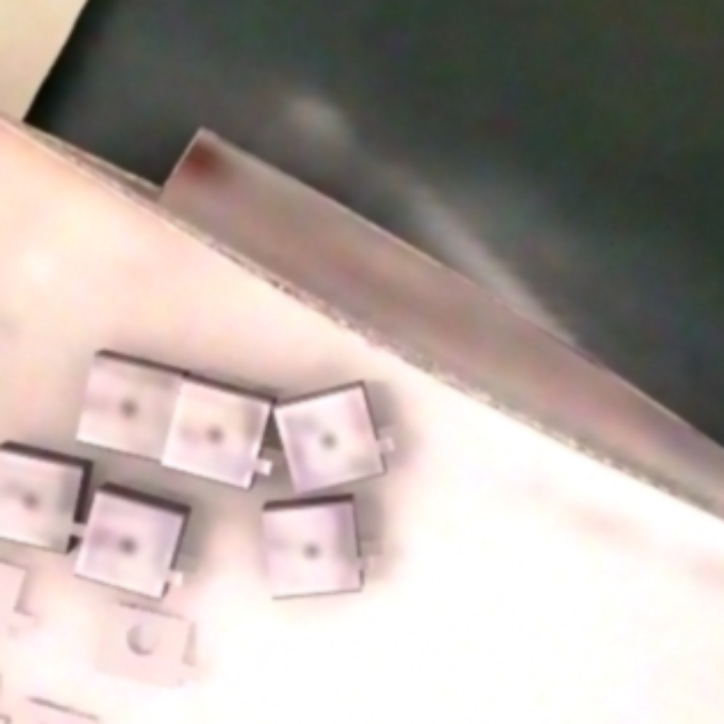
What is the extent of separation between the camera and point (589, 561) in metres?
0.15

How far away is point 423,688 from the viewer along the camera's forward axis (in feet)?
0.53

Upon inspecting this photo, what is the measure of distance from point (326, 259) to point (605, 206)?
0.249 ft

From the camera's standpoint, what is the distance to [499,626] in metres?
0.16

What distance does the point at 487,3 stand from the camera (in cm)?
19.3

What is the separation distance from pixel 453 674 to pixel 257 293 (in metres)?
0.08

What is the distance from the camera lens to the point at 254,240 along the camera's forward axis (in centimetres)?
16.4

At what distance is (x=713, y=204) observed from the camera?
191 mm

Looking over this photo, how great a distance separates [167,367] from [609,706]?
4.17 inches

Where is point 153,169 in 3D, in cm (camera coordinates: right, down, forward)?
(-5.2, -4.9, 21.0)

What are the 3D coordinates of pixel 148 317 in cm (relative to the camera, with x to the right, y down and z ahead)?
(-3.9, -0.9, 15.5)

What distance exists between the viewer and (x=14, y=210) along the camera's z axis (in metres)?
0.15

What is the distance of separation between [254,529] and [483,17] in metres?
0.13

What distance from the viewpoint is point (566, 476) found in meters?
0.15

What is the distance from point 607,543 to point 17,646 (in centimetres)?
11.5

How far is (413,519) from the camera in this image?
0.510 feet

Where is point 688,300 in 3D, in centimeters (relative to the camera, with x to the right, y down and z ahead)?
(8.1, -1.5, 19.5)
